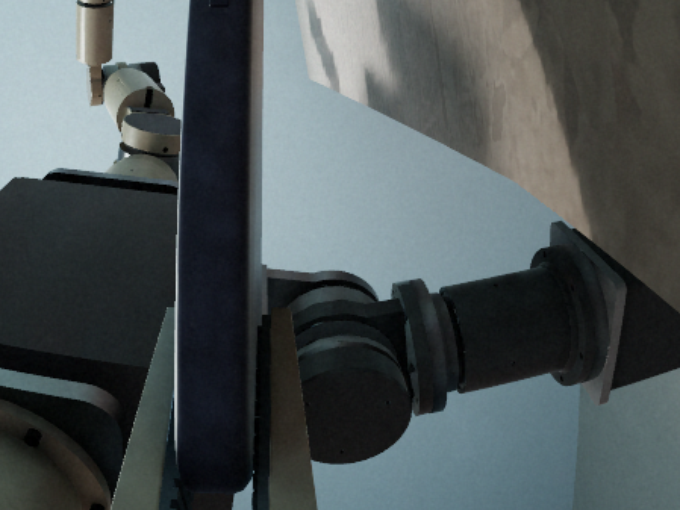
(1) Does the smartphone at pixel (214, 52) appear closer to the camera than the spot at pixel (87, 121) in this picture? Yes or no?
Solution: Yes
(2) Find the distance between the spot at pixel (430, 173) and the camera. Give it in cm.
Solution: 192.4 cm
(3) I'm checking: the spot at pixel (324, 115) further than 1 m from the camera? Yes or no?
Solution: Yes
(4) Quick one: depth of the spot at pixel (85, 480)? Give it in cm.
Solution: 32.0 cm
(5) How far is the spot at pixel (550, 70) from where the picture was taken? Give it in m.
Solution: 0.153 m
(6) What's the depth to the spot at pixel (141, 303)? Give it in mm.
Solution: 402 mm
